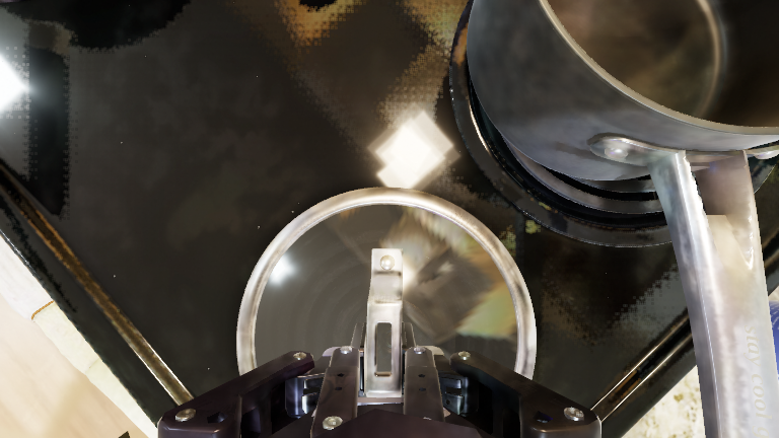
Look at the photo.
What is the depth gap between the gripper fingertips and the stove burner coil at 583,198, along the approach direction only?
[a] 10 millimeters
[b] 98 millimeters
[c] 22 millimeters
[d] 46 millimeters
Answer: d
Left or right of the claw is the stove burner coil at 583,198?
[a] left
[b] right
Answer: b
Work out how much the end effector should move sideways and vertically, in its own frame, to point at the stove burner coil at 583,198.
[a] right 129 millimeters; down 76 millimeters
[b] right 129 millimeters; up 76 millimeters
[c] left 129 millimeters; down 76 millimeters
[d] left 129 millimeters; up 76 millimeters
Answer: b
